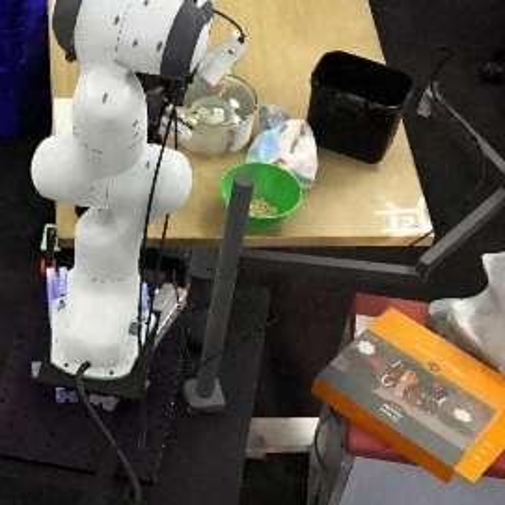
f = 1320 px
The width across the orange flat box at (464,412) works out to 0.35 metres.
